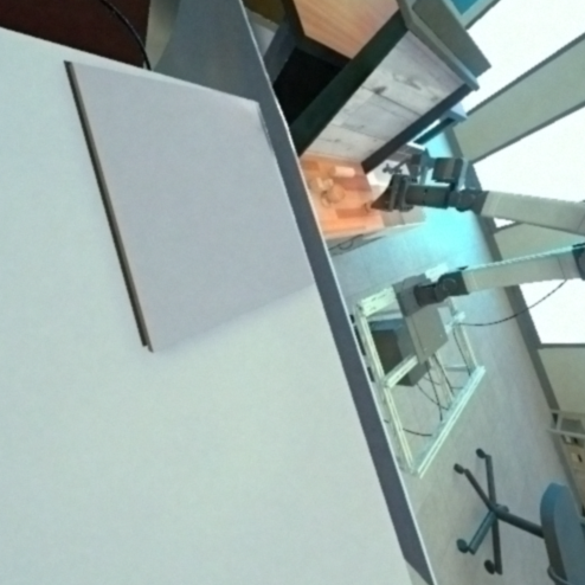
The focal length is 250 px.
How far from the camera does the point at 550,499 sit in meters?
1.34

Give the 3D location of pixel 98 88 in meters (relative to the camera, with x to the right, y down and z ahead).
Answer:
(-0.198, -0.213, 0.251)

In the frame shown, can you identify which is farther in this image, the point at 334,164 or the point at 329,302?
the point at 334,164

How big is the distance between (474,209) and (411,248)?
1546 millimetres

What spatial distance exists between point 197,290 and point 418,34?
515 millimetres

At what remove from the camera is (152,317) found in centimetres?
24.8

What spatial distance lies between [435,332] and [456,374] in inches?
62.49

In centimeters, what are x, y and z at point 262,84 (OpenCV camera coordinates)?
(-5.2, -37.2, 40.5)

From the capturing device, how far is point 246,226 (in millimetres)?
318

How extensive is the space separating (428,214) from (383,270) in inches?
42.77

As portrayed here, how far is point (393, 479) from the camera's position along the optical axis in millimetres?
399

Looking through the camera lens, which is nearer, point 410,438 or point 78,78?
point 78,78

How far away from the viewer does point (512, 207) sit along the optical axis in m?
0.46

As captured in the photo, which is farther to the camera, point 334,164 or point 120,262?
point 334,164

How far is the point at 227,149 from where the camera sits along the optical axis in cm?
32.1

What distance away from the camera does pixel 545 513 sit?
1.29 m

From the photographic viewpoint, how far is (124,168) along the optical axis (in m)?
0.25
